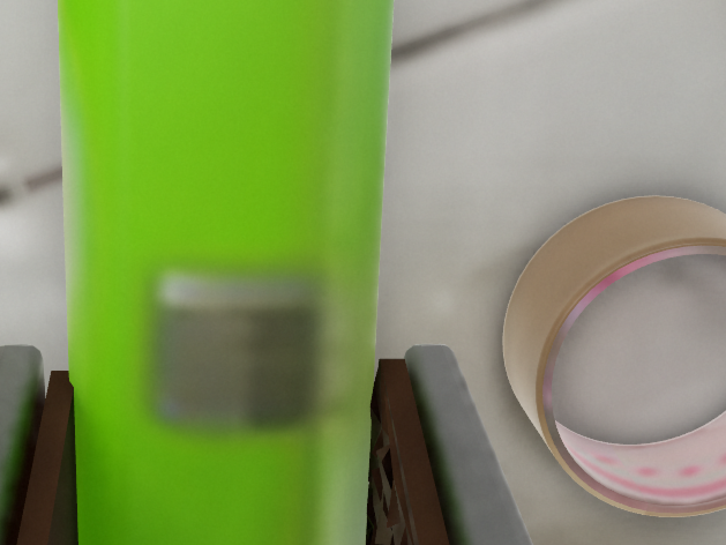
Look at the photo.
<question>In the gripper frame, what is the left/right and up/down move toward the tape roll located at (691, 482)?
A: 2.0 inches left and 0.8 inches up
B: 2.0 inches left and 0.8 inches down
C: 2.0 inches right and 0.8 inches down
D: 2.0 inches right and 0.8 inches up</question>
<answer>C</answer>
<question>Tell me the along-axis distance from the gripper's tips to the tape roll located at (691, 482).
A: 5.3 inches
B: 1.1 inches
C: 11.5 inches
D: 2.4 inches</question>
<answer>B</answer>
